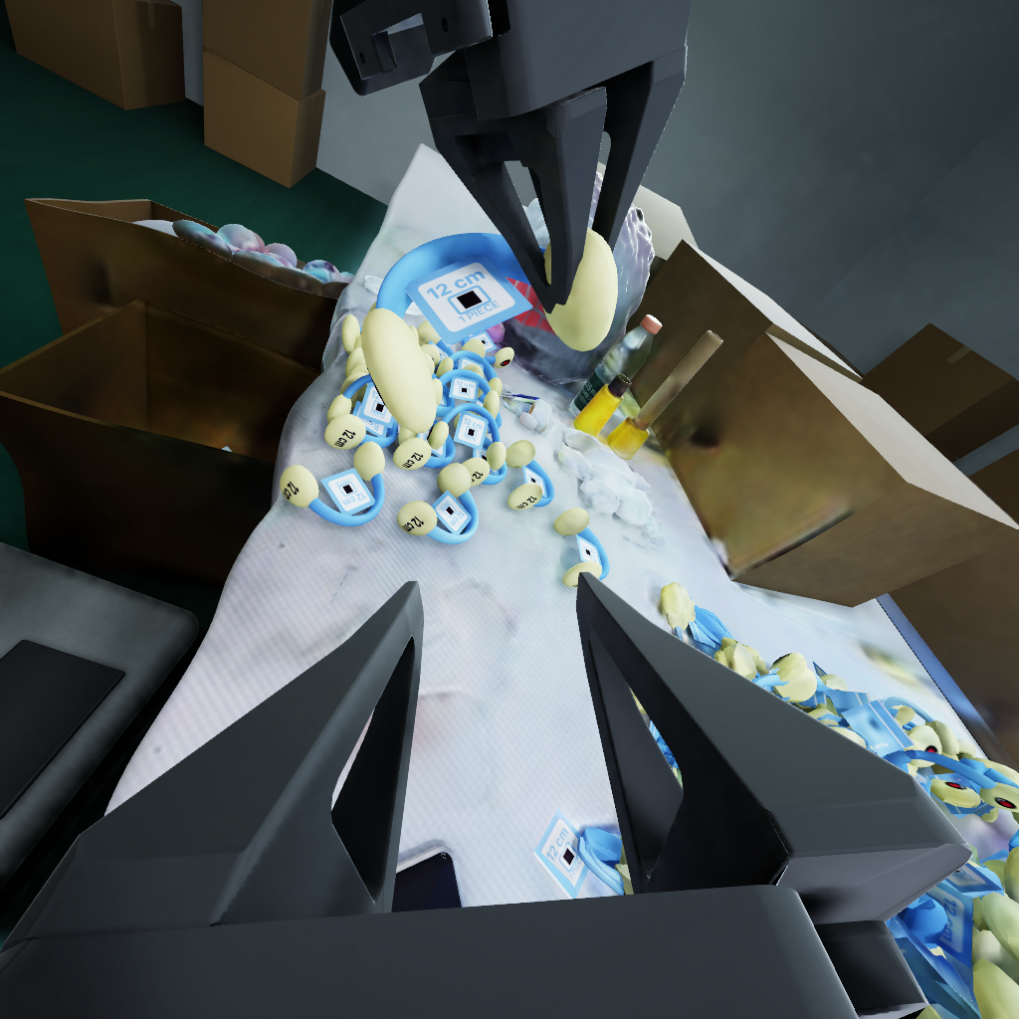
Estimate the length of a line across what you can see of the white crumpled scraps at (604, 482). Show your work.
Real size ≈ 22.3 cm
Edges: (561, 443), (660, 532)
Size in the image = √((660 − 561)² + (532 − 443)²) = 133 px
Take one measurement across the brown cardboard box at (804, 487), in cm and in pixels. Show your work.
Real size ≈ 53.6 cm
Edges: (700, 391), (908, 584)
Size in the image = √((908 − 700)² + (584 − 391)²) = 284 px
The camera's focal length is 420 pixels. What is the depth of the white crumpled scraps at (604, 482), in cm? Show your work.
Depth = focal length × real size ÷ size in the image = 420 × 22.3 ÷ 133 = 70.4 cm
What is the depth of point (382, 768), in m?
0.089
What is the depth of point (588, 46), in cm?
11.0
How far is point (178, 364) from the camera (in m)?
0.929
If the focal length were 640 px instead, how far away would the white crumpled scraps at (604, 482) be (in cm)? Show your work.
Depth = focal length × real size ÷ size in the image = 640 × 22.3 ÷ 133 = 107.3 cm
